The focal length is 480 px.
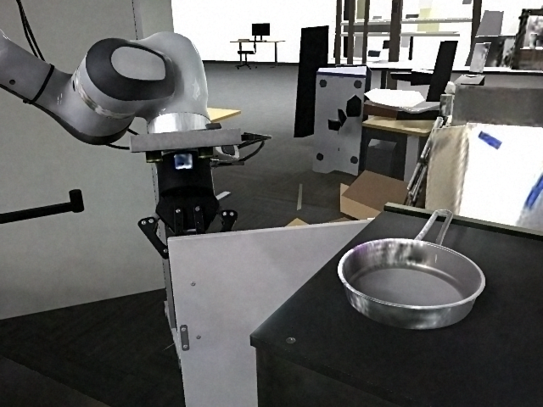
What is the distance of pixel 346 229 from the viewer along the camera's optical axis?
0.601 m

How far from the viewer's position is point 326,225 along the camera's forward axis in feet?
1.960

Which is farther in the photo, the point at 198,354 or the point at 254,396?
the point at 254,396

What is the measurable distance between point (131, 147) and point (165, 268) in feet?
5.540

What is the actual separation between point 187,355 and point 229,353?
5.6 cm

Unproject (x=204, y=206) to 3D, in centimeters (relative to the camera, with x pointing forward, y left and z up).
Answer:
(64.3, 8.9, -0.4)

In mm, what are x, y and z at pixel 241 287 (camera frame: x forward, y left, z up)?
(606, 38, -106)

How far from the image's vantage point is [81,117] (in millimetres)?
653

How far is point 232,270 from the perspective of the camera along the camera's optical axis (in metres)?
0.595

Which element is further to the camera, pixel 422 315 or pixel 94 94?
pixel 94 94

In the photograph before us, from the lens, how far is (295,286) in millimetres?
619

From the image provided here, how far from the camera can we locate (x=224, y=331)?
2.050ft

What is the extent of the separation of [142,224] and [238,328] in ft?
0.609

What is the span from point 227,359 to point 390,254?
292 millimetres

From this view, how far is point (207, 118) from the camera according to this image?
66.8cm

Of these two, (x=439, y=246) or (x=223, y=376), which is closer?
(x=439, y=246)

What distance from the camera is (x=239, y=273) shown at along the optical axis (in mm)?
598
